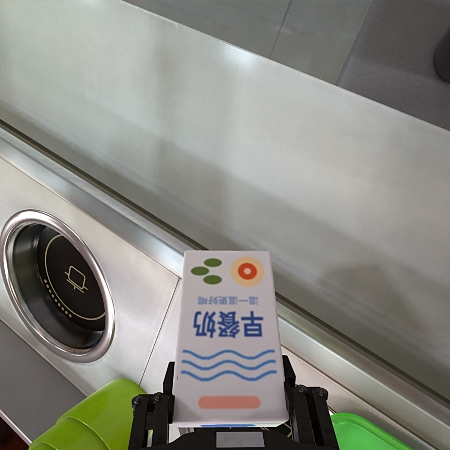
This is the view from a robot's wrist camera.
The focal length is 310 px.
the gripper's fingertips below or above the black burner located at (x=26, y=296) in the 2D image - Below
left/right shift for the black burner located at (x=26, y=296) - Left: 0.318 meters
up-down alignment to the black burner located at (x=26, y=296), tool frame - Down: 0.094 meters
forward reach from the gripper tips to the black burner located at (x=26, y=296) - 0.300 meters
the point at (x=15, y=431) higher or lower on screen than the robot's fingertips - Lower
